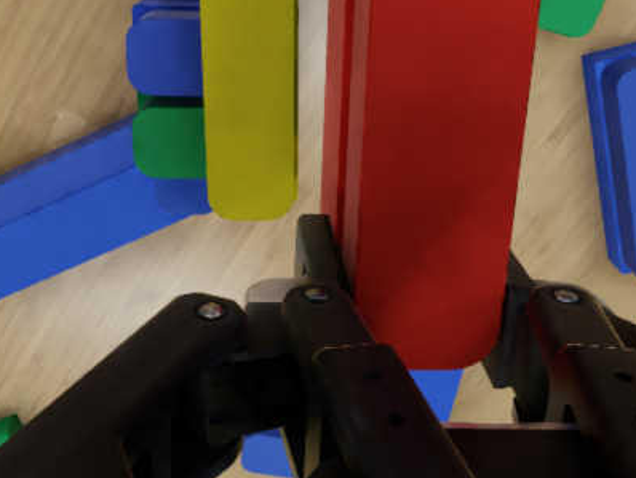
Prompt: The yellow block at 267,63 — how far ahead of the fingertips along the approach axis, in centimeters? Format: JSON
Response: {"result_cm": 6.4}

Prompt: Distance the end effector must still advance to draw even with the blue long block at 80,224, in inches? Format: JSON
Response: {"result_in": 8.3}

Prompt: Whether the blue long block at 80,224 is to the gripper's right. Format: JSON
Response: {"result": false}

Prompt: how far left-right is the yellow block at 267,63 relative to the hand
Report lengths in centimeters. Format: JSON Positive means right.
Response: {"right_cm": -2.9}

